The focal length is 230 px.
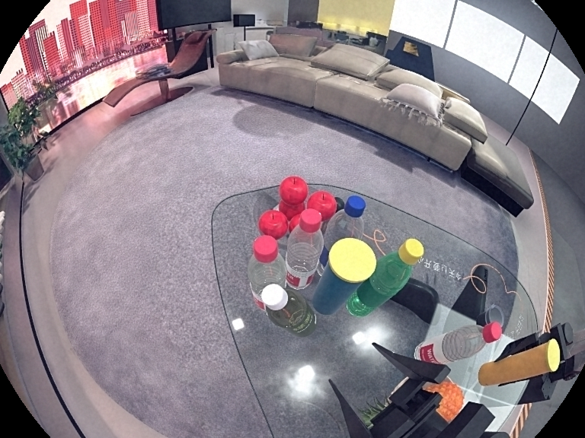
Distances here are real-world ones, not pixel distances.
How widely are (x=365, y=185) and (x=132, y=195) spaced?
140.8cm

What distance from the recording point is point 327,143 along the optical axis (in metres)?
1.528

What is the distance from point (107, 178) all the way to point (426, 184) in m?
2.250

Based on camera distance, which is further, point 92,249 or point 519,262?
point 519,262

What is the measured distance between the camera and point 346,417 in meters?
0.177

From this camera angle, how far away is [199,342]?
0.693 metres

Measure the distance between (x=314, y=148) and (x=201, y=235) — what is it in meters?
0.935

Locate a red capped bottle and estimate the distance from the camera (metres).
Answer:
(299,271), 0.398 metres

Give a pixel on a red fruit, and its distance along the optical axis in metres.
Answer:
[276,230], 0.475 metres

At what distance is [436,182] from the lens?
1371 millimetres

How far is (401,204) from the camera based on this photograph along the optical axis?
1.198 metres

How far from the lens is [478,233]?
1105 millimetres

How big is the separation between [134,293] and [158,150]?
108.6cm

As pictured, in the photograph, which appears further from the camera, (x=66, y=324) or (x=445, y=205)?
(x=445, y=205)

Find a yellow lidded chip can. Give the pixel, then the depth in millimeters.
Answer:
(492,369), 293 millimeters

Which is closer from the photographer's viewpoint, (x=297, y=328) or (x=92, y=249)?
(x=297, y=328)

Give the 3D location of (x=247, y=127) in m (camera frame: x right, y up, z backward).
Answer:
(-0.343, 0.706, -1.612)

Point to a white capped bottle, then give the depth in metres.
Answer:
(295,321), 0.302 metres

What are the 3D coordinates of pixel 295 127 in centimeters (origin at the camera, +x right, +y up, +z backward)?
(2.7, 71.1, -164.6)

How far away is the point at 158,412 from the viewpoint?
0.490 m

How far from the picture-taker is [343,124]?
1.748m
